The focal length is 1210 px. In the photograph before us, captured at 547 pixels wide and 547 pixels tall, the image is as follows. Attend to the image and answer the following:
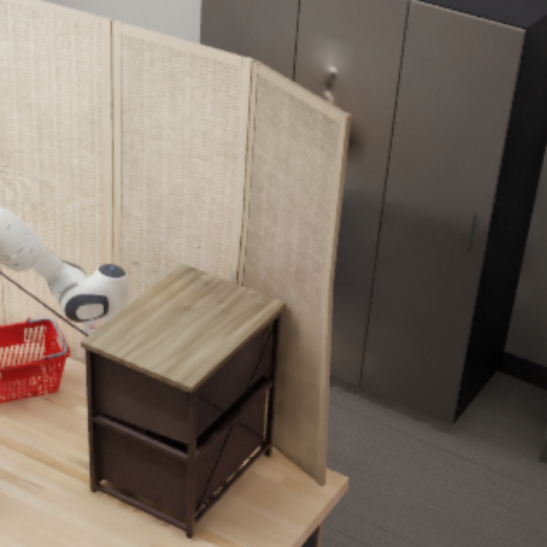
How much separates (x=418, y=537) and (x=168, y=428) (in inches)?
61.18

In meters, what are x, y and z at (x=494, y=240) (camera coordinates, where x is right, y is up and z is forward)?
(0.767, 0.114, 4.166)

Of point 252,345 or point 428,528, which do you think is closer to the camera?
point 252,345

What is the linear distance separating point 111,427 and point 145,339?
0.246 meters

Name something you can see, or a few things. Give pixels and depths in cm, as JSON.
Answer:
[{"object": "brown drawer chest", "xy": [183, 371], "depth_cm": 268.1}, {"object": "red shopping basket", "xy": [4, 387], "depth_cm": 335.1}]

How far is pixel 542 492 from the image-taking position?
4.281 metres

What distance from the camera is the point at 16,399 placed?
3306 millimetres

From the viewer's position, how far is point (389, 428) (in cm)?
453.9

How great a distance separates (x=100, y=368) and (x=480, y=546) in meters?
1.783

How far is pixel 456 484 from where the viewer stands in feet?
14.088

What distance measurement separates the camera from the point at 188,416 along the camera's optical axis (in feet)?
8.863

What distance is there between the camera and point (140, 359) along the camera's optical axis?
2710mm

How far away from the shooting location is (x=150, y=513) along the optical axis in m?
2.932

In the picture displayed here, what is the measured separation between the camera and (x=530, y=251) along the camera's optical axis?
4.588m

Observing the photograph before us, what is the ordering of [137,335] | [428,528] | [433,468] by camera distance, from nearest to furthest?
[137,335]
[428,528]
[433,468]

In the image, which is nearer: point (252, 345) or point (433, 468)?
point (252, 345)

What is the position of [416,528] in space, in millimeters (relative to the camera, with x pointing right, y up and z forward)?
(489, -872, 4086)
